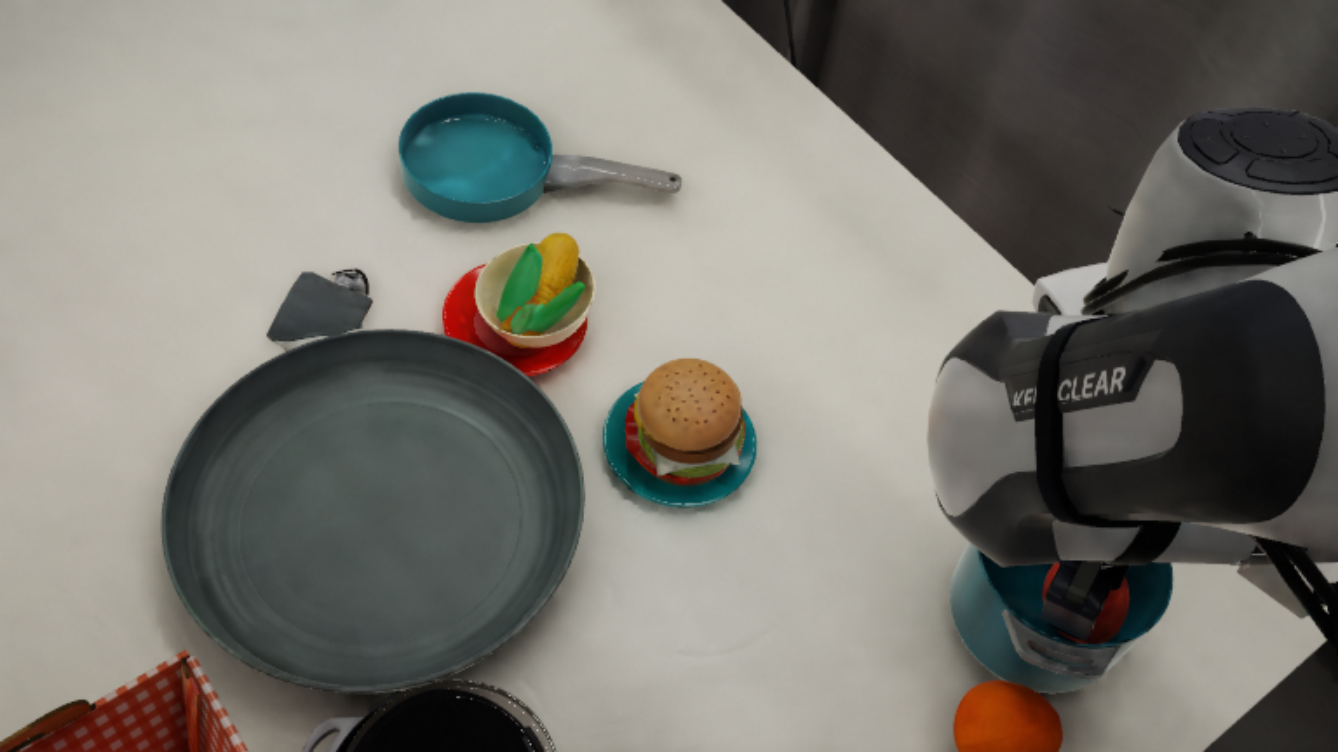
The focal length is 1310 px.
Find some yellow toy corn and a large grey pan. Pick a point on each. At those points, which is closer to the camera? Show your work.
Yellow toy corn: at (551, 270), depth: about 87.6 cm
Large grey pan: at (389, 577), depth: about 78.9 cm
Comparison: 78.9 < 87.6
Closer to the camera: large grey pan
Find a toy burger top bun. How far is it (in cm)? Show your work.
Position in the image: (689, 390)
Edges: (637, 404), (740, 404)
Size in the image = 740 - 637 = 103 px
Physical size: about 6.4 cm
Depth = focal length * physical size / size in the image = 1310 * 6.4 / 103 = 81.4 cm
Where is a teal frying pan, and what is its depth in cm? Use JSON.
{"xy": [467, 147], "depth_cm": 100.3}
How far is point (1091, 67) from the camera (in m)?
1.539
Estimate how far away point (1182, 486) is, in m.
0.338
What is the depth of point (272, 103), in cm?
101.9
